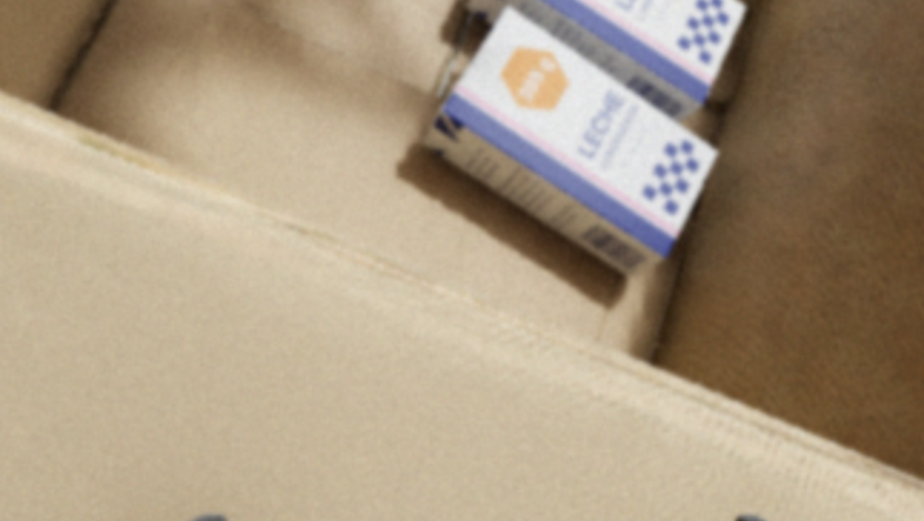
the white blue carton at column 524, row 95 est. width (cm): 7
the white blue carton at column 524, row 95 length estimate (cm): 12
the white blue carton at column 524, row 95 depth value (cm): 38
